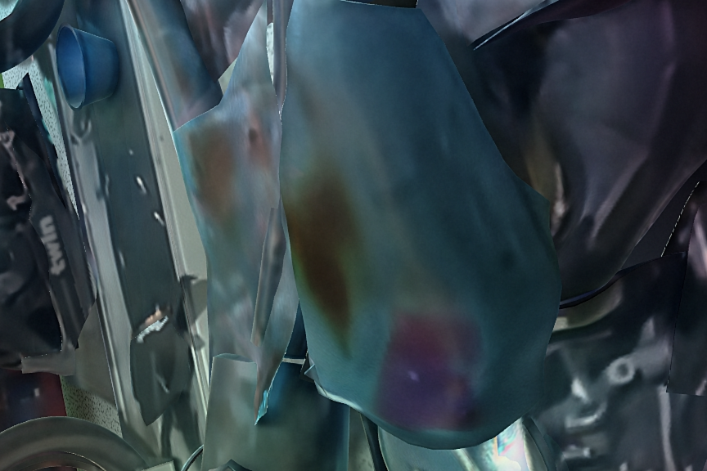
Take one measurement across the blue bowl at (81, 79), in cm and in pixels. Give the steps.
True span ≈ 16.6 cm
Edges: (83, 31), (92, 102)
Span in the image = √((92 - 83)² + (102 - 31)²) = 72 px
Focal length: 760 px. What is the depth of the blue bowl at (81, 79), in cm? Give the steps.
Depth = focal length × true span / span in the image = 760 × 16.6 / 72 = 175.2 cm
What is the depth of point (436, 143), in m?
0.185
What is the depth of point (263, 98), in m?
0.237
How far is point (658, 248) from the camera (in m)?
0.386
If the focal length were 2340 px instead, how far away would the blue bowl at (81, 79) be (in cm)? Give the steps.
Depth = focal length × true span / span in the image = 2340 × 16.6 / 72 = 539.5 cm
